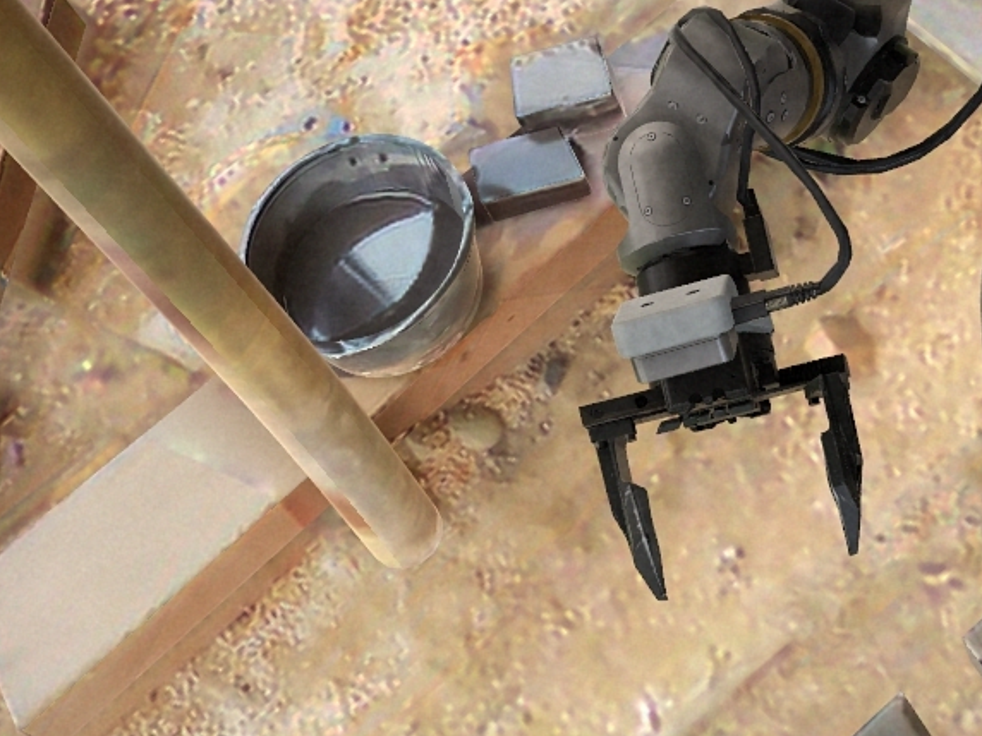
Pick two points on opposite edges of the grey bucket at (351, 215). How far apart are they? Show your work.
True size: about 22.1 cm
Edges: (302, 158), (456, 342)
Size in the image = sqrt((456 - 302)^2 + (342 - 158)^2) = 240 px
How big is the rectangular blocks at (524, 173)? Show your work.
True size: about 9.6 cm
Edges: (477, 187), (576, 159)
Size in the image = sqrt((576 - 477)^2 + (187 - 159)^2) = 103 px
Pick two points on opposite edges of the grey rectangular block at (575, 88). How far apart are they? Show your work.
True size: about 9.8 cm
Edges: (513, 104), (616, 79)
Size in the image = sqrt((616 - 513)^2 + (104 - 79)^2) = 106 px
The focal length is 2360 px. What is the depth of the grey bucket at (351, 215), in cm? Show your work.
Distance from the camera = focal length * true size / size in the image = 2360 * 22.1 / 240 = 217.3 cm
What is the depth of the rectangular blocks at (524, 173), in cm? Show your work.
Distance from the camera = focal length * true size / size in the image = 2360 * 9.6 / 103 = 220.0 cm
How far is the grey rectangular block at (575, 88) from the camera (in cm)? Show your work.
Distance from the camera = focal length * true size / size in the image = 2360 * 9.8 / 106 = 218.2 cm
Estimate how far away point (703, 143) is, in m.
1.034
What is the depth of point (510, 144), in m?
2.180
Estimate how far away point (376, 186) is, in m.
2.183
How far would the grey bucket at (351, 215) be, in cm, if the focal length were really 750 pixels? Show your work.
Distance from the camera = focal length * true size / size in the image = 750 * 22.1 / 240 = 69.1 cm
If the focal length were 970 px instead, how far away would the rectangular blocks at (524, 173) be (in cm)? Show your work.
Distance from the camera = focal length * true size / size in the image = 970 * 9.6 / 103 = 90.4 cm
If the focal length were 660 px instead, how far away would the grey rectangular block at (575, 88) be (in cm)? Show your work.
Distance from the camera = focal length * true size / size in the image = 660 * 9.8 / 106 = 61.0 cm
